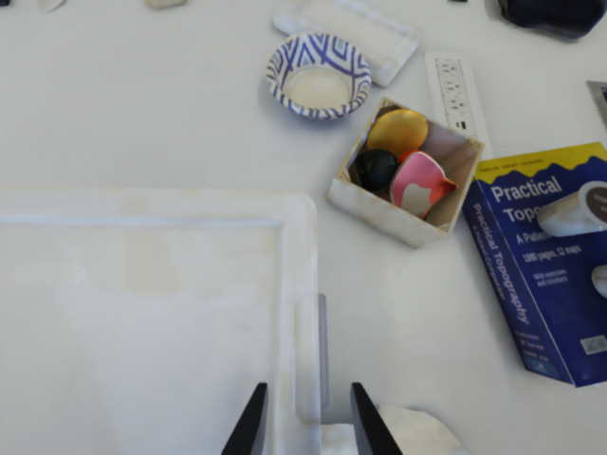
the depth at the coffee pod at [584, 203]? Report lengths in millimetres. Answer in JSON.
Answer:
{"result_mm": 198}
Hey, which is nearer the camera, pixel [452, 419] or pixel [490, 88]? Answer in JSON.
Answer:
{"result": "pixel [452, 419]"}
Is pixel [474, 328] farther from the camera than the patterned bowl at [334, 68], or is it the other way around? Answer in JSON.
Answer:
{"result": "patterned bowl at [334, 68]"}
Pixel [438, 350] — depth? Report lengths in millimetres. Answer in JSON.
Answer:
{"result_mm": 241}
